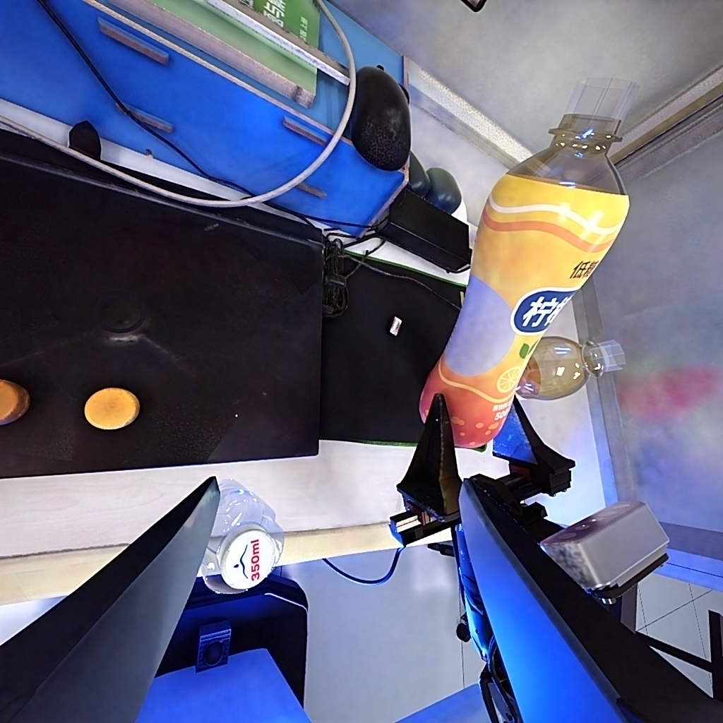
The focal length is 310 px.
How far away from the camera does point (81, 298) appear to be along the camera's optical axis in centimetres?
24.1

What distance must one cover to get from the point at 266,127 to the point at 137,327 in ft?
0.707

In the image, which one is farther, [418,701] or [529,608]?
[418,701]

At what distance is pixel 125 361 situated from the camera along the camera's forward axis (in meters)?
0.248

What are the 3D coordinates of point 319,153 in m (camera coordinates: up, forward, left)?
(0.209, 0.308, 0.042)

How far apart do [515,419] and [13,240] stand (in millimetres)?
409

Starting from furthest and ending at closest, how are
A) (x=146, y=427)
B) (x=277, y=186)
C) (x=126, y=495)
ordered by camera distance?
(x=277, y=186) > (x=126, y=495) > (x=146, y=427)

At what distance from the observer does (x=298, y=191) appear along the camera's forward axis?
0.354m

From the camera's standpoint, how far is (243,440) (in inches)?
11.12

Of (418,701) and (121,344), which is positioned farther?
(418,701)

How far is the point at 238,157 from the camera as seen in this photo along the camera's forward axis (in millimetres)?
314

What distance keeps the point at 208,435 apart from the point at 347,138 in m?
0.315

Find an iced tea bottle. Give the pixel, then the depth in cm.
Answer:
[560, 187], 14.0 cm

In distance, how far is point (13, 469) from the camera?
0.686 ft

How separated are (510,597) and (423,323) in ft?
1.308

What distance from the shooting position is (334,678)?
1024mm

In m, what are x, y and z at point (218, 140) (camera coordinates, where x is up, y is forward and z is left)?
(0.215, 0.297, 0.139)

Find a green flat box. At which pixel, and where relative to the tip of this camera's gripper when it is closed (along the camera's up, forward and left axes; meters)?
(226,31), offset (0.306, 0.139, 0.101)

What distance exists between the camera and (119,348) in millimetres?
248
